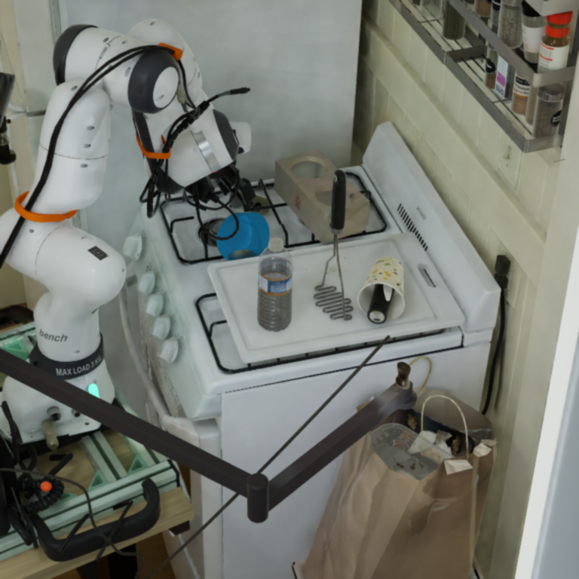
**Check the photo: how much farther is point (251, 168) than the potato masher seen at (338, 213) (metres)?**
0.58 m

**How far do you reckon the stove grate seen at (212, 324) is from the potato masher seen at (338, 213) (metres)?**
0.34 m

**how far away is the water bottle seen at (268, 316) from the camera in this shot
Measure in metres.**
2.36 m

**Give the depth of the stove grate seen at (212, 324) relative to the camera. Measure in metres.**
2.43 m

**What is the true 3D distance from point (127, 446) to point (535, 386) (metres)?**
0.77 m

**How far is the water bottle seen at (268, 316) to point (251, 168) (metres)?**
0.61 m

**the camera and point (467, 276) more than 1.6 m apart? Yes or no?**
yes

**What is the distance between the camera and point (492, 211) (metres)?**
2.41 m

